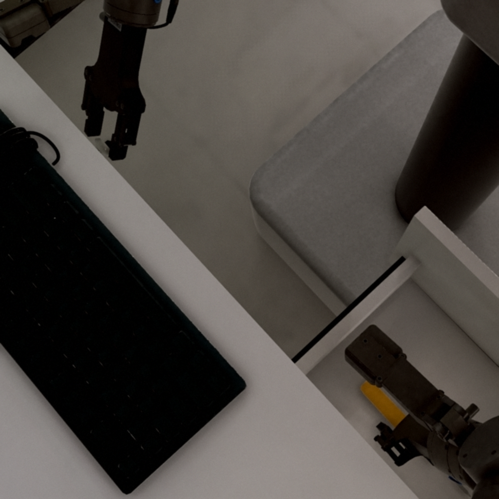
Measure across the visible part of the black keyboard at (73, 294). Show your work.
Physical size: about 14.1 cm
Edge pixels: (5, 349), (128, 251)
Size in pixels = sqrt((128 - 5)^2 + (349 - 251)^2) = 157 px
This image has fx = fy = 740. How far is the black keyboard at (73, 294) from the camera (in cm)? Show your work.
Depth = focal length * physical size / size in pixels = 740 * 14.1 / 157 = 66.5 cm
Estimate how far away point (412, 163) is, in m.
1.036
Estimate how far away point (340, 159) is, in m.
1.231
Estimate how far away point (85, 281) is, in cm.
68.3
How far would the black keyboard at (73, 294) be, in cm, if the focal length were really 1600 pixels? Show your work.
Depth = focal length * physical size / size in pixels = 1600 * 14.1 / 157 = 143.7 cm
